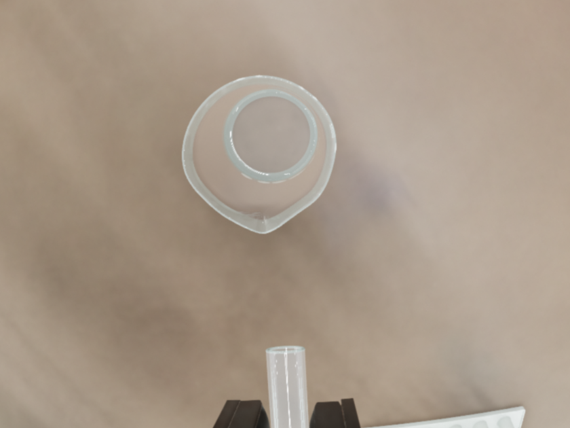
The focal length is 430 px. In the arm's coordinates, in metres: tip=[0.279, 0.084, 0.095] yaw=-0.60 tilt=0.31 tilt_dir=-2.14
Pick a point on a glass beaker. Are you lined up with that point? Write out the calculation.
Glass beaker: at (238, 170)
Spot straight below the gripper: (295, 258)
Offset right in the picture ≈ -0.036 m
Offset up in the picture ≈ 0.072 m
Picture right, in the arm's axes = (cos(yaw), sin(yaw)) = (cos(-0.60), sin(-0.60)) = (0.825, -0.565)
Picture up, in the arm's axes = (-sin(yaw), cos(yaw)) = (0.565, 0.825)
Move = offset right * picture right + offset up * picture up = -0.036 * (0.825, -0.565) + 0.072 * (0.565, 0.825) = (0.011, 0.080) m
New position = tip + move = (0.279, 0.084) + (0.011, 0.080) = (0.290, 0.164) m
Distance to move = sqrt(0.011^2 + 0.080^2) = 0.081 m
Lined up (within 0.02 m)? 0.081 >= 0.02, so no
